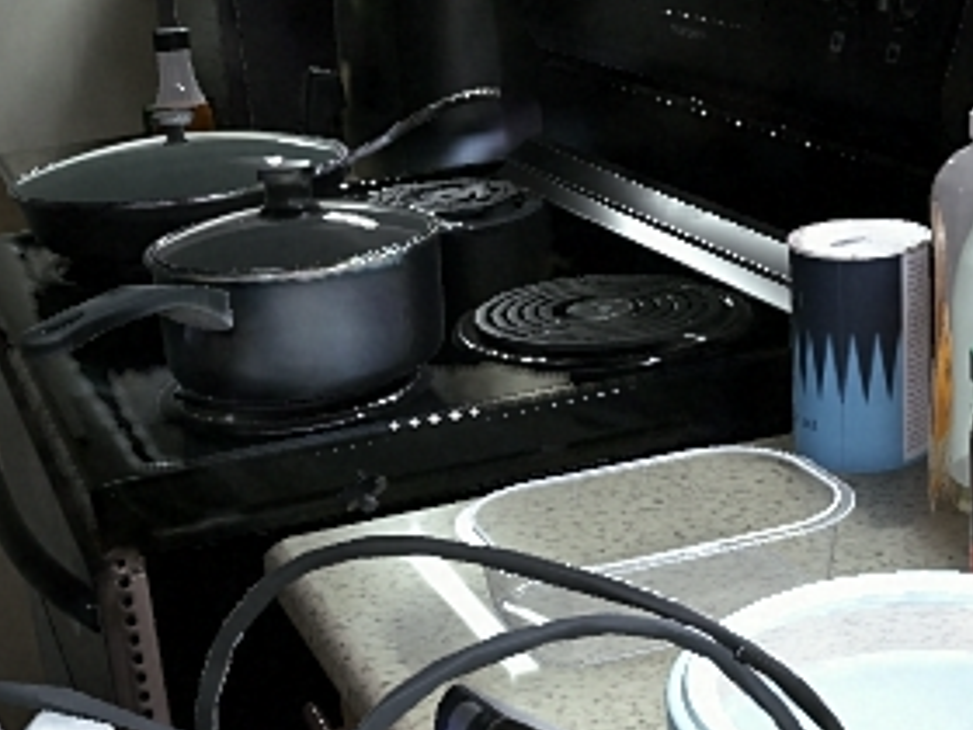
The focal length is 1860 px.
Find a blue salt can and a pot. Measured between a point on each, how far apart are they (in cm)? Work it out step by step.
Blue salt can: pixel (839, 307), depth: about 111.2 cm
Pot: pixel (311, 311), depth: about 114.3 cm
Offset in the image plane: about 32.0 cm
Depth offset = 114.3 - 111.2 = 3.1 cm
Total distance = sqrt(offset in the image plane^2 + depth offset^2) = sqrt(32.0^2 + 3.1^2) = 32.1 cm
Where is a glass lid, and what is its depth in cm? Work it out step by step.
Location: (258, 252)
Edge pixels: (177, 231), (414, 205)
Span in pixels = sqrt((414 - 177)^2 + (231 - 205)^2) = 238 px
Physical span: about 16.0 cm
Distance = focal length * physical span / span in pixels = 1860 * 16.0 / 238 = 125.0 cm
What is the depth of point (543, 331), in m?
1.29
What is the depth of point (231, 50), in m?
2.14
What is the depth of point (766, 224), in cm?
147.6
